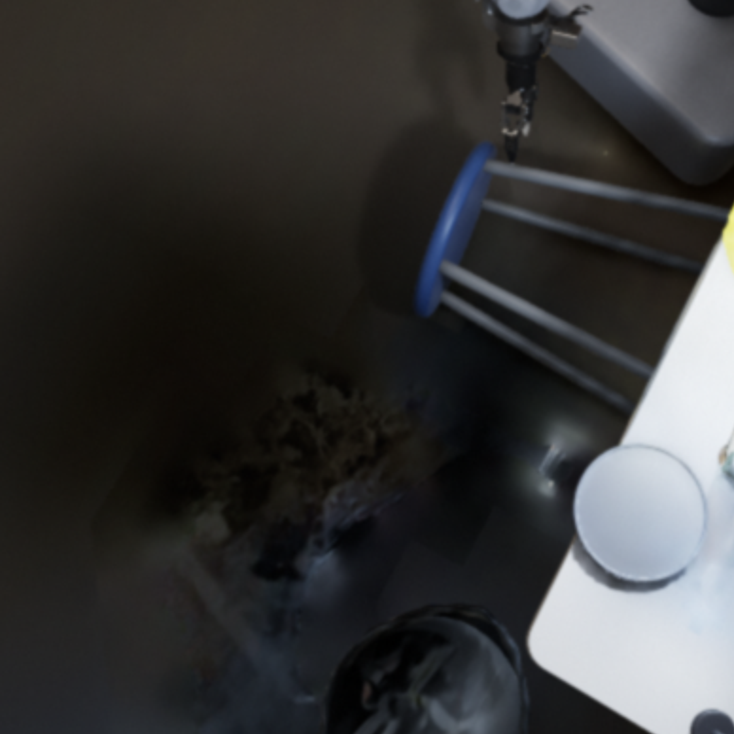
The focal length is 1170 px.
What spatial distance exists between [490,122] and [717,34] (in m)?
0.474

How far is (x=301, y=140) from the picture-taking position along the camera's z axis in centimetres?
223.7

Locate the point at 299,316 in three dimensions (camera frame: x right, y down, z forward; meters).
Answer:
(-0.122, -0.095, 2.169)

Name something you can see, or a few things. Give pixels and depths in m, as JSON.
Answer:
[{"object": "stool", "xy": [470, 186], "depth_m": 1.860}]

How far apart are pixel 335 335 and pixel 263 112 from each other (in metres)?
0.470

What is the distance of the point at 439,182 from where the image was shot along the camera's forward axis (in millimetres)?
2201

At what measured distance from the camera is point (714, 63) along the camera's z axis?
1.930 meters

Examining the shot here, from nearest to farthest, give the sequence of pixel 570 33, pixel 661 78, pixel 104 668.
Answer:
pixel 570 33
pixel 661 78
pixel 104 668

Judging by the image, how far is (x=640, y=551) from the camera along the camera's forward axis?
1271mm

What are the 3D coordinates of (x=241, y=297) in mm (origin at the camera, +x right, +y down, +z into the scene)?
(-230, -131, 2184)

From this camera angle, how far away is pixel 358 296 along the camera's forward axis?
2169 millimetres

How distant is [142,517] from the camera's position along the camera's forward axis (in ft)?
6.951

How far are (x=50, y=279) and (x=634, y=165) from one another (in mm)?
1119

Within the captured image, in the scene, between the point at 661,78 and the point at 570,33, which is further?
the point at 661,78

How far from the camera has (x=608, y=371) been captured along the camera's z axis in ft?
6.913

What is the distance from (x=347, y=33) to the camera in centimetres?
227.6

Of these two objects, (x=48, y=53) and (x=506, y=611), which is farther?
(x=48, y=53)

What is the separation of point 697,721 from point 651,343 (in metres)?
0.981
